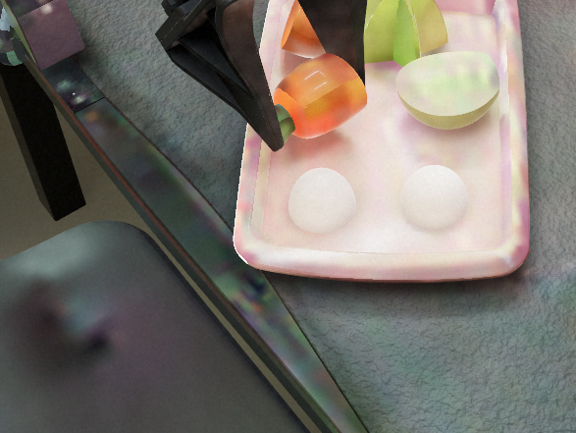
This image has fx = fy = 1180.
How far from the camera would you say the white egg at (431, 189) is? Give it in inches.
Around 23.8 inches

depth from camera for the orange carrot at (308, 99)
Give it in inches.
Around 24.1 inches

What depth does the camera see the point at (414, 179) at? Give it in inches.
Around 24.1 inches

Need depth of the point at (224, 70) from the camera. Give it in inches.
Around 23.6 inches

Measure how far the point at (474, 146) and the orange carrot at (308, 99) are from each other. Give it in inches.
Around 3.9 inches

